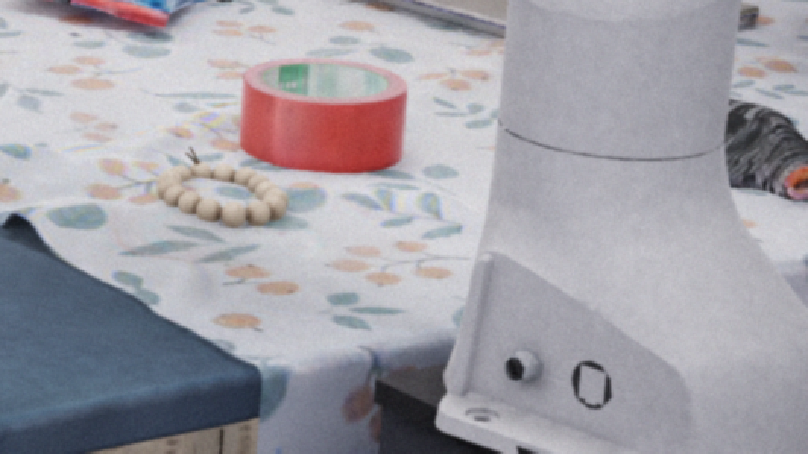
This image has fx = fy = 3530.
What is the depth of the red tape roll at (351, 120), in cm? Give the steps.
Actual span ≈ 9.9 cm
Opposite edges: (241, 110), (405, 120)
Apparent span = sqrt((405 - 241)^2 + (120 - 110)^2) = 164 px
Depth = focal length * actual span / apparent span = 3530 * 9.9 / 164 = 213.1 cm
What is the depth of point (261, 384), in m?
1.780
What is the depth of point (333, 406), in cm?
181.1
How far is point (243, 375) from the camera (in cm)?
177.4
